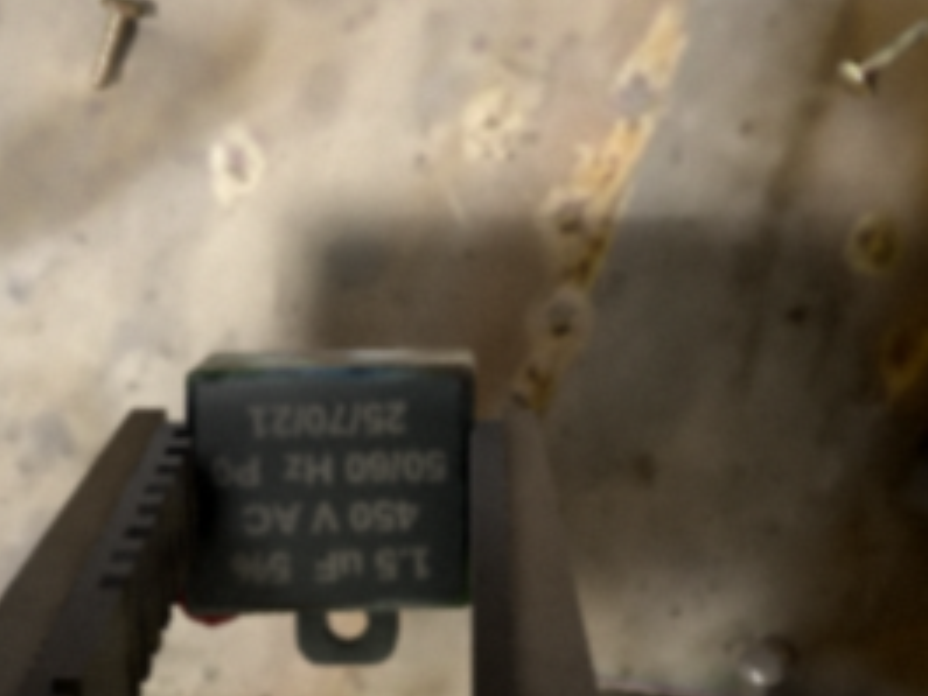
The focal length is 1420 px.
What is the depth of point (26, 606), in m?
0.11
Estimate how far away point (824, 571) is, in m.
0.22
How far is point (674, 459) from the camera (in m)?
0.22
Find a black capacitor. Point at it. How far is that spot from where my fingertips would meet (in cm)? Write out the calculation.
Where the fingertips would meet: pixel (334, 470), depth ≈ 14.3 cm
Black capacitor: pixel (386, 442), depth ≈ 13.8 cm
Forward = object depth − fingertip depth = 13.8 − 14.3 = -0.5 cm
Right of the fingertips ≈ 0.6 cm
Down from the fingertips ≈ -0.4 cm
Total distance = √(forward² + right² + down²) = √((-0.5)² + 0.6² + (-0.4)²) = 0.9 cm
